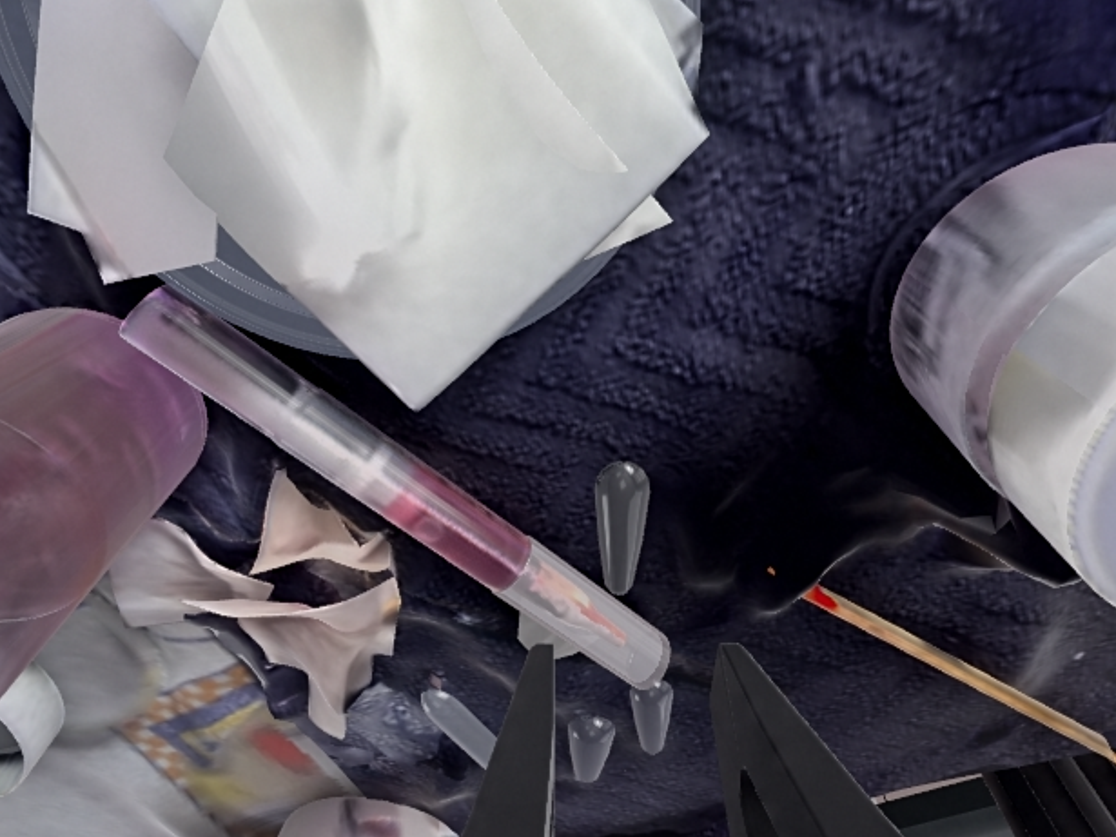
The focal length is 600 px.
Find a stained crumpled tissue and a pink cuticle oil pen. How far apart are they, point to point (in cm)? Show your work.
Stained crumpled tissue: at (155, 572), depth ~ 12.3 cm
Pink cuticle oil pen: at (387, 489), depth ~ 11.0 cm
Difference in the image plane ~ 5.5 cm
Depth difference = 12.3 - 11.0 = 1.3 cm
Total distance = sqrt(difference in the image plane**2 + depth difference**2) = sqrt(5.5**2 + 1.3**2) = 5.7 cm
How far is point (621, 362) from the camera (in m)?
0.110
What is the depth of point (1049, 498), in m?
0.068
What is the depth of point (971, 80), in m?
0.089
